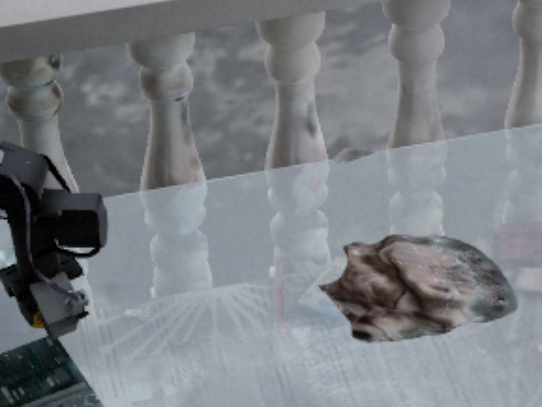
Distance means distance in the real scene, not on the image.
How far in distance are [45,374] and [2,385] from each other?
0.201 feet

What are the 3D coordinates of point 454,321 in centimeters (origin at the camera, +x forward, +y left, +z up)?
(299.5, -25.6, -16.5)

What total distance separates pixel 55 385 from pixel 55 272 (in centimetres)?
17.0

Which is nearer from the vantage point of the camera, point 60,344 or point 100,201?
point 100,201

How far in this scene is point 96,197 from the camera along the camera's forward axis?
9.242 ft

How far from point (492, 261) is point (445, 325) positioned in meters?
0.136

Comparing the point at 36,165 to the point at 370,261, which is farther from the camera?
the point at 370,261

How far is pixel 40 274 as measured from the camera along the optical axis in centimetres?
276.7

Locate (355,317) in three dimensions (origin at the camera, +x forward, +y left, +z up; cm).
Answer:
(301.3, -11.8, -16.0)

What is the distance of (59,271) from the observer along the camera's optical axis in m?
2.890

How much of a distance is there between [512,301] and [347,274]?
236mm

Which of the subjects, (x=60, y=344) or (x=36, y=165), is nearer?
(x=36, y=165)

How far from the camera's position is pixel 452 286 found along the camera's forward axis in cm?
300.2

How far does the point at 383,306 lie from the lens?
302.7 centimetres

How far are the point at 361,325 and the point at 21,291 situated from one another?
0.478m

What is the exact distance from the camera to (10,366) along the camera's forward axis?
298.0cm

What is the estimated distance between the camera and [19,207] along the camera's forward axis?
2779 millimetres

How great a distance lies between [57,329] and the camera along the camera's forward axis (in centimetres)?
284.1

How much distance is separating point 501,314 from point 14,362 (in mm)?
683

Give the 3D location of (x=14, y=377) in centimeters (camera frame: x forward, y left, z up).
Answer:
(295.5, 35.4, -24.0)

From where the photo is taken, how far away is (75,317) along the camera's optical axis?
112.31 inches
